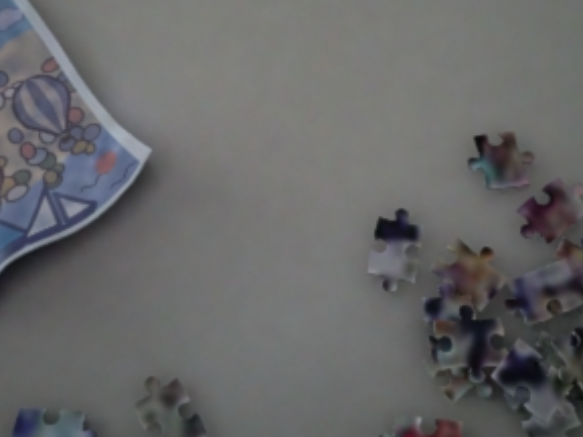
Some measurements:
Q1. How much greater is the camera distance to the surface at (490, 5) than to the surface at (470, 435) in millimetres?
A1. 57

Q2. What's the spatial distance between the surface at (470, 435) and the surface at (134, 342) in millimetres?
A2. 104

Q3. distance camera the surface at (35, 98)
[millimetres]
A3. 253

